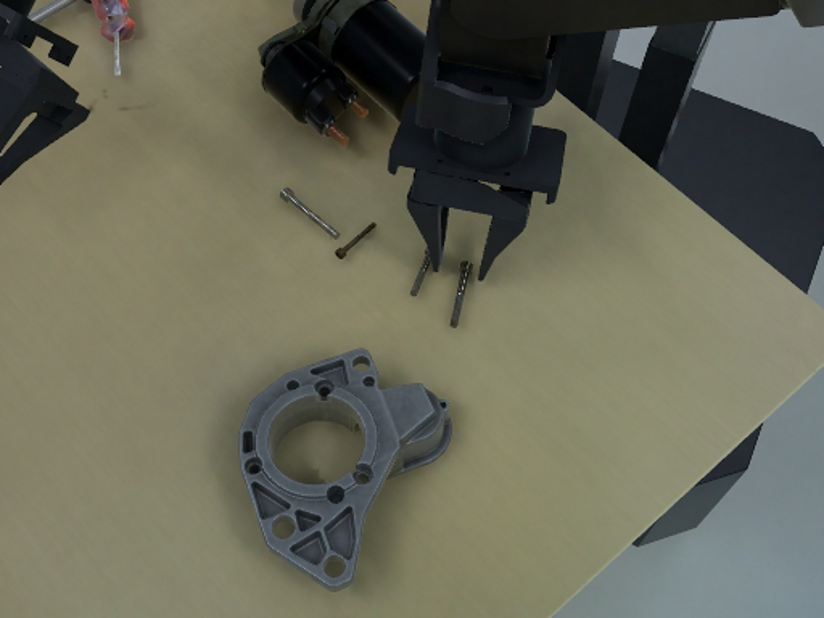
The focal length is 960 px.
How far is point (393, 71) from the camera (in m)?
0.678
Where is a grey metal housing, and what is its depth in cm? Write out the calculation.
Position in the image: (333, 519)
Edge pixels: (265, 544), (378, 383)
Span in the image = √((378 − 265)² + (544 − 383)²) = 197 px
Physical span ≈ 11.3 cm
Depth = focal length × physical span ÷ span in the image = 960 × 11.3 ÷ 197 = 55.1 cm
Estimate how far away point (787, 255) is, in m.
1.251
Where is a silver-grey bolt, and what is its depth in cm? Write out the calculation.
Position in the image: (288, 197)
Edge pixels: (281, 189), (336, 239)
Span in the image = √((336 − 281)² + (239 − 189)²) = 74 px
Physical span ≈ 5.5 cm
Depth = focal length × physical span ÷ span in the image = 960 × 5.5 ÷ 74 = 71.4 cm
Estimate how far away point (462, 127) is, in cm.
53.6
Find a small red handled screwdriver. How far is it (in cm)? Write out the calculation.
Position in the image: (113, 32)
Edge pixels: (104, 38), (135, 29)
Span in the image = √((135 − 104)² + (38 − 29)²) = 32 px
Physical span ≈ 2.4 cm
Depth = focal length × physical span ÷ span in the image = 960 × 2.4 ÷ 32 = 72.0 cm
